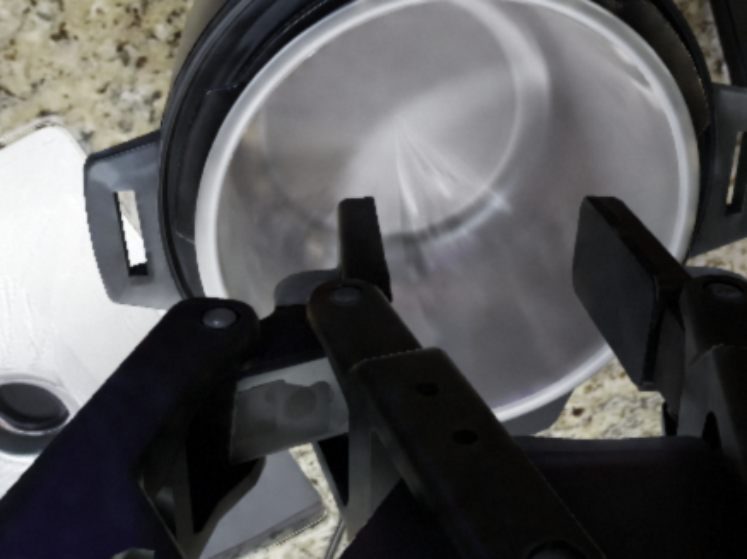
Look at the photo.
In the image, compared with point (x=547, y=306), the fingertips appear higher.
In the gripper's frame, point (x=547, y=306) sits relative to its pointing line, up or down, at 5.0 inches down.
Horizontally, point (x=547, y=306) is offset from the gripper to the right.
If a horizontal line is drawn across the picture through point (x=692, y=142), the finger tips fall below it.
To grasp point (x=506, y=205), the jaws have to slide right.
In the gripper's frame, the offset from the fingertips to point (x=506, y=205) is 2.9 inches right, 4.4 inches down and 10.3 inches forward.
